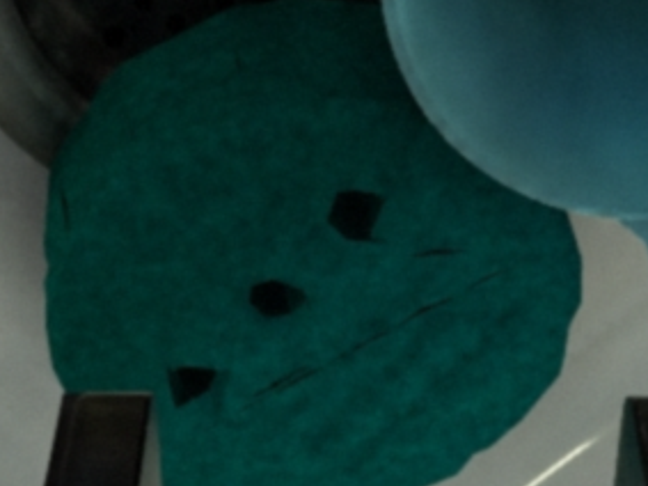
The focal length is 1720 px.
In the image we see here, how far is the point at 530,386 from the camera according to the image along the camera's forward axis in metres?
0.320

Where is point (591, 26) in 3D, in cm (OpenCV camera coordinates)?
(4.6, -3.7, 29.9)

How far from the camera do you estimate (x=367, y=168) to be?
0.955 ft

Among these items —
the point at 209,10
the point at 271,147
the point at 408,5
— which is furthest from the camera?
the point at 209,10

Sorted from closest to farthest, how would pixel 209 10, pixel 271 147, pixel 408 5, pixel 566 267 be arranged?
pixel 408 5
pixel 271 147
pixel 566 267
pixel 209 10

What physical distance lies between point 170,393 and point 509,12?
9.0 centimetres

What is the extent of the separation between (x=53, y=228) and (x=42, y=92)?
0.091 ft

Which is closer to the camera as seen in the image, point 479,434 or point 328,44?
point 328,44

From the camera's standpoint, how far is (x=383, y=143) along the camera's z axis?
28.9 centimetres

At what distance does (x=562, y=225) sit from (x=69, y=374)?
0.091 m

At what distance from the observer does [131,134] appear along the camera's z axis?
0.292 meters

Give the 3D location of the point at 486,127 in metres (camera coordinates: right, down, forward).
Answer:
(0.025, -0.018, 0.266)

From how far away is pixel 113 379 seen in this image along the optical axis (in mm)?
307

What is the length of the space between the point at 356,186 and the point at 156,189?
34 millimetres

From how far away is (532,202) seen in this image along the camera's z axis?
0.301m

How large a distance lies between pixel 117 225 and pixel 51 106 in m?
0.042

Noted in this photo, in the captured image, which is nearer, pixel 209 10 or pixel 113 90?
pixel 113 90

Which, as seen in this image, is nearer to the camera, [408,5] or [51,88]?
[408,5]

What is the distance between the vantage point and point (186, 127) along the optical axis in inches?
11.18

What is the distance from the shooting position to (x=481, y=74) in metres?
0.275

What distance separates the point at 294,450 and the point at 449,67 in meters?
0.090

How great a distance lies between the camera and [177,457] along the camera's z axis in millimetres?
319

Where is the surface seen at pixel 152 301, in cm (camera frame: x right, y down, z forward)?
(-3.0, 1.0, 29.9)
